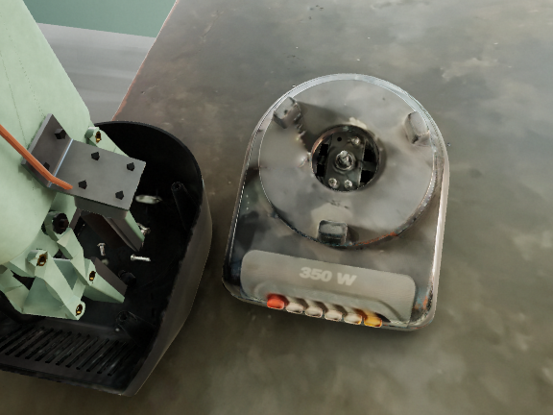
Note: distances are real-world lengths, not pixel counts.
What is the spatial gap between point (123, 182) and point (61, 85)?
0.051 metres

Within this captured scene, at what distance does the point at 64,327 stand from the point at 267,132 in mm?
199

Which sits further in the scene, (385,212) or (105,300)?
(105,300)

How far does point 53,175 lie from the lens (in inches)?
7.60

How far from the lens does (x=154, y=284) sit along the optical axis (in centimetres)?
33.1

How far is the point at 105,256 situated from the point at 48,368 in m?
0.096

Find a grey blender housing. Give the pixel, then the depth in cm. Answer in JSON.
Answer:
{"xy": [348, 258], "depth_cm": 26.5}

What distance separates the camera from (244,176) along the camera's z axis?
0.288 m

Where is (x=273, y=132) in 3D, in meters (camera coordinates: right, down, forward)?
(-0.002, -0.050, 0.283)

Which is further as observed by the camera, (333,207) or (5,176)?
(333,207)

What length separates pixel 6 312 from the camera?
293mm

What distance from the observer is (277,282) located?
0.902ft

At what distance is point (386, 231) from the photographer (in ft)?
0.847

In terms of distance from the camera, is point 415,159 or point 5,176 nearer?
point 5,176

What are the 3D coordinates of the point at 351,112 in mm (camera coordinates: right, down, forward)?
(50, -62, 278)

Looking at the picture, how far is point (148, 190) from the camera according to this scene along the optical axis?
0.376 m

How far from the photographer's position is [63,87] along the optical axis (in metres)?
0.201

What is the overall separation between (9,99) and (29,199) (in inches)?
1.63
